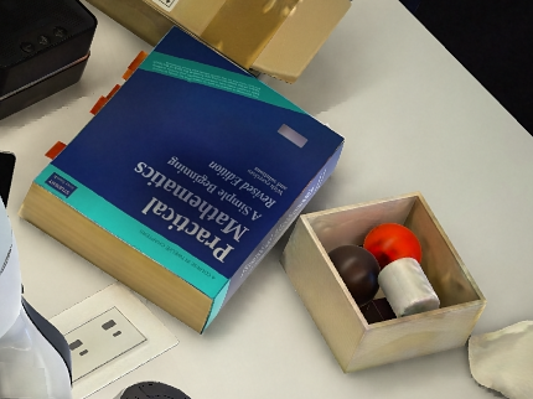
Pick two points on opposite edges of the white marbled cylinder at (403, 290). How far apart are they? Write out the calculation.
Actual size ≈ 3.6 cm
Edges: (388, 300), (426, 278)
Apparent size = √((426 - 388)² + (300 - 278)²) = 44 px
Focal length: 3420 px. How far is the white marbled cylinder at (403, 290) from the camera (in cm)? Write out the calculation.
Depth = focal length · actual size / apparent size = 3420 · 3.6 / 44 = 279.8 cm
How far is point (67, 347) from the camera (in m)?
2.32
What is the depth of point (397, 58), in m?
3.09
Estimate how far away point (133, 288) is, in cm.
282.3
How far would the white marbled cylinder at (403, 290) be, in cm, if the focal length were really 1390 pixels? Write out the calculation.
Depth = focal length · actual size / apparent size = 1390 · 3.6 / 44 = 113.7 cm
